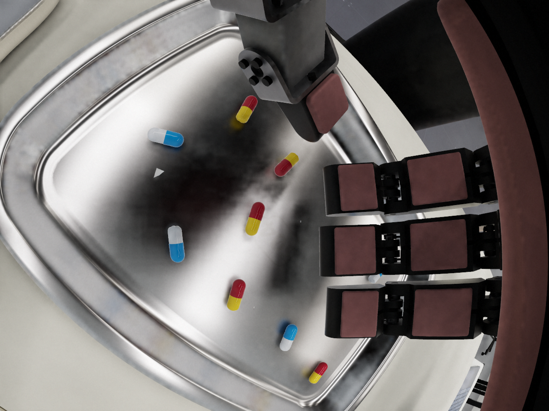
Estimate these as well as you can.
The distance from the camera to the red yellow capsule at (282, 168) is fifteen centimetres.
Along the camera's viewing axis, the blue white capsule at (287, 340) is fifteen centimetres out.
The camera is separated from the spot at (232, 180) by fourteen centimetres.
